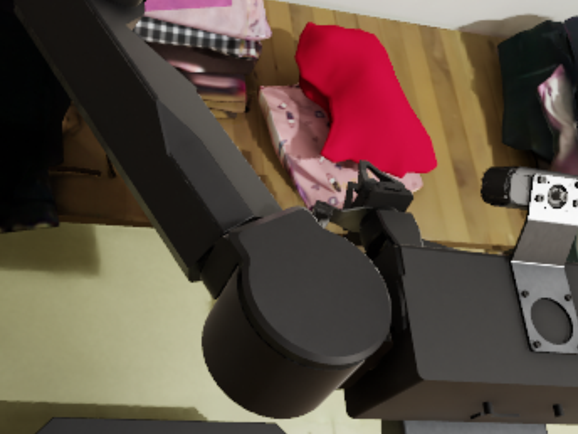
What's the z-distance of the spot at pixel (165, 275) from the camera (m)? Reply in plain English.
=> The z-distance from the camera to the spot at pixel (165, 275) is 2.08 m.
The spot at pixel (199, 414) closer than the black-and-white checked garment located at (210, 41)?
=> No
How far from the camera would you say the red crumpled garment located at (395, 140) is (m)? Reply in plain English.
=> By my estimate, the red crumpled garment located at (395, 140) is 1.30 m from the camera.
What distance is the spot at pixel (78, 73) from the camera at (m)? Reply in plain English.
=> Seen from the camera, the spot at pixel (78, 73) lies at a depth of 0.69 m.
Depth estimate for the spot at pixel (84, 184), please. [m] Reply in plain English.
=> From the viewpoint of this photo, the spot at pixel (84, 184) is 1.18 m away.
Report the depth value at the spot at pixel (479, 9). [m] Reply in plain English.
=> Relative to the camera, the spot at pixel (479, 9) sits at a depth of 1.66 m.
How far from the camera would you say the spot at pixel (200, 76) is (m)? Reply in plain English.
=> The camera is separated from the spot at pixel (200, 76) by 1.27 m.
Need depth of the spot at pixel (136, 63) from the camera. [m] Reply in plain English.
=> The depth of the spot at pixel (136, 63) is 0.67 m.
